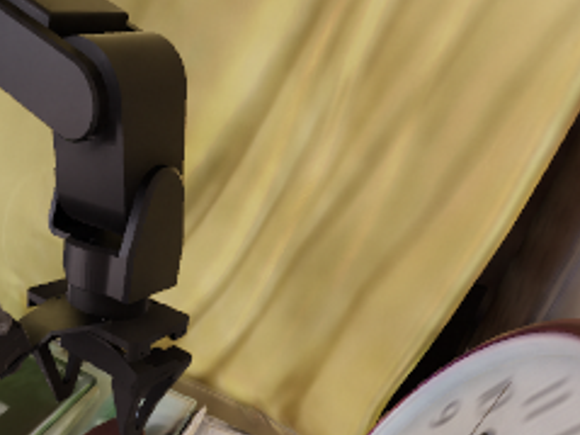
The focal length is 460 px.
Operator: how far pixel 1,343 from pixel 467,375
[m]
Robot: about 0.319 meters
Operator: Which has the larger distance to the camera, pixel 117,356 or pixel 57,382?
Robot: pixel 57,382
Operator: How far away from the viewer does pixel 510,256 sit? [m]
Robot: about 0.712 meters
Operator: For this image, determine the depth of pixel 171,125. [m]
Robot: about 0.265 meters
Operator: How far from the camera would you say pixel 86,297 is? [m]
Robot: about 0.259 meters
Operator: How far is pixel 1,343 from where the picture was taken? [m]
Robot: about 0.193 meters
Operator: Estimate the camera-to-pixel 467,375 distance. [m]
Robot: about 0.367 meters
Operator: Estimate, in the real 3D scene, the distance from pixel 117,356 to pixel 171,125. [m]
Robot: about 0.141 meters
